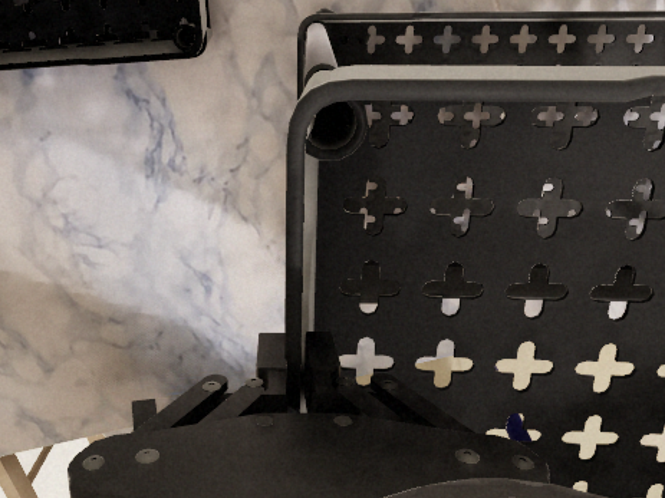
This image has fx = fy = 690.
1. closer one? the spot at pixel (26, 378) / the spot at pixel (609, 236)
The spot at pixel (609, 236)
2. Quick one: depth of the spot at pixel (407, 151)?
21.0 cm
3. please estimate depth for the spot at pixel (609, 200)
21.7 cm
